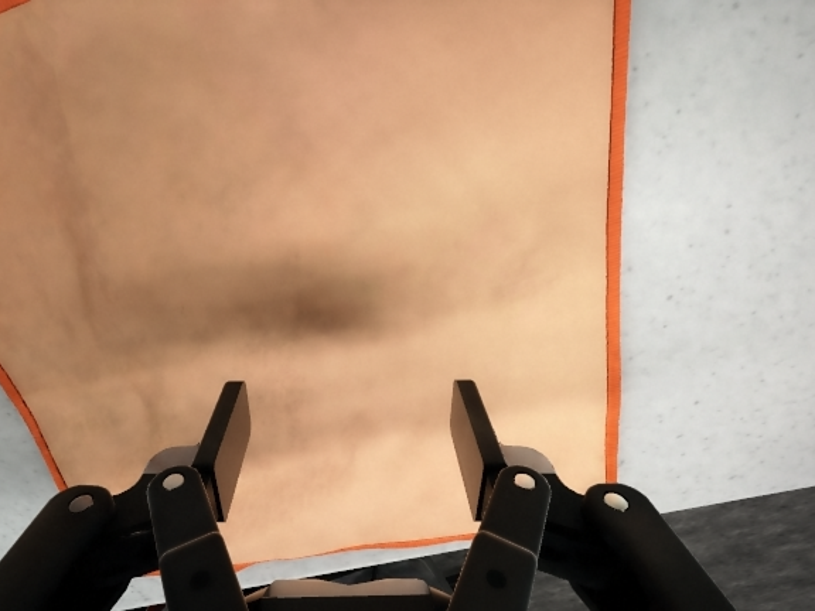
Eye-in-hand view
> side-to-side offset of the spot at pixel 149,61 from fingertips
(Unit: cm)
6.9 cm to the left.
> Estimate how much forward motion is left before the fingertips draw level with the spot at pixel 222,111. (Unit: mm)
~47 mm.
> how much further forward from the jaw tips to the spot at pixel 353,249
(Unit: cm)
~4.4 cm.
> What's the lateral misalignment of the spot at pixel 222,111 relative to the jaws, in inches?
1.8 in to the left.
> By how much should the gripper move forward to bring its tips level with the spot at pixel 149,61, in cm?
~4.8 cm.
